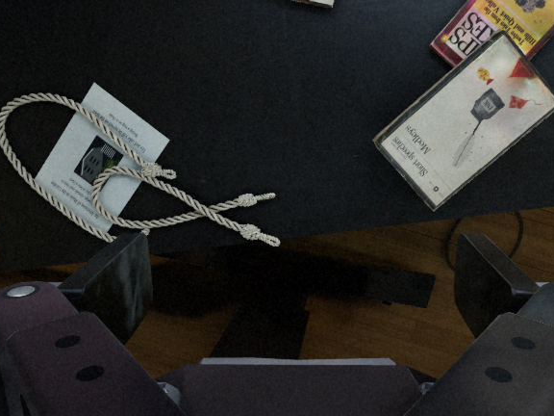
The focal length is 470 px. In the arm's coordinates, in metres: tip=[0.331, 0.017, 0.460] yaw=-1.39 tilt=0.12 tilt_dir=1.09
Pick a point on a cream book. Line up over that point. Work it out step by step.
Cream book: at (434, 155)
Going straight down, the gripper lands at: (346, 142)
Error right in the picture ≈ 0.099 m
Error up in the picture ≈ -0.007 m
Picture right, in the arm's axes = (cos(yaw), sin(yaw)) = (cos(-1.39), sin(-1.39)) = (0.180, -0.984)
Picture up, in the arm's axes = (-sin(yaw), cos(yaw)) = (0.984, 0.180)
Move = error right × picture right + error up × picture up = 0.099 × (0.180, -0.984) + (-0.007) × (0.984, 0.180) = (0.011, -0.099) m
Target = tip + move = (0.331, 0.017) + (0.011, -0.099) = (0.342, -0.082) m
Length of the move = √(0.011² + (-0.099)²) = 0.100 m
Lined up to begin with (within 0.02 m)? 0.100 ≥ 0.02, so no
